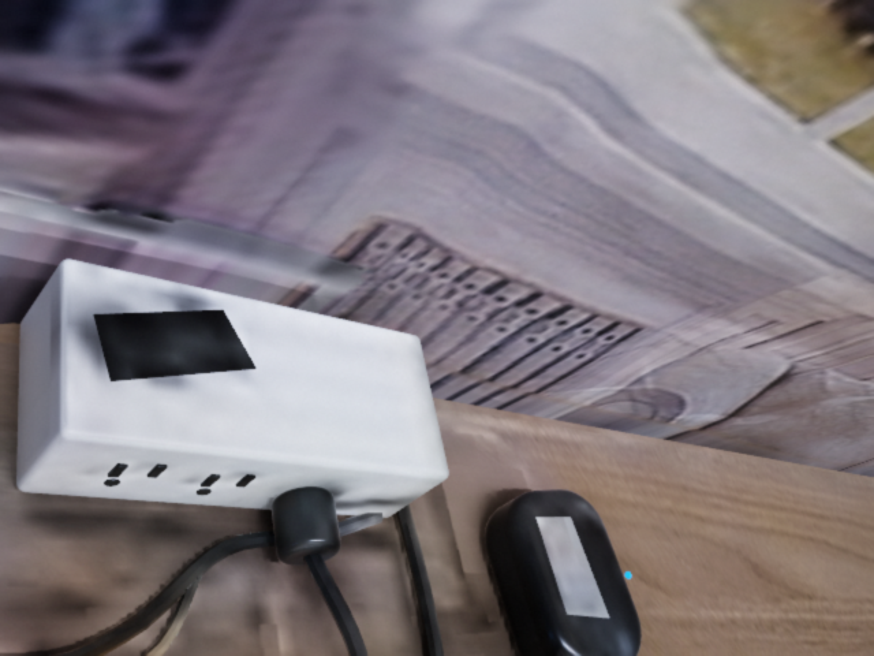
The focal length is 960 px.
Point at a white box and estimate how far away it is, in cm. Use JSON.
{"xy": [305, 440], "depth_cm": 31.4}
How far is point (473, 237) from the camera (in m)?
0.362
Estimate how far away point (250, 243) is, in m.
0.352
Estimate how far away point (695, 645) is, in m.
0.452
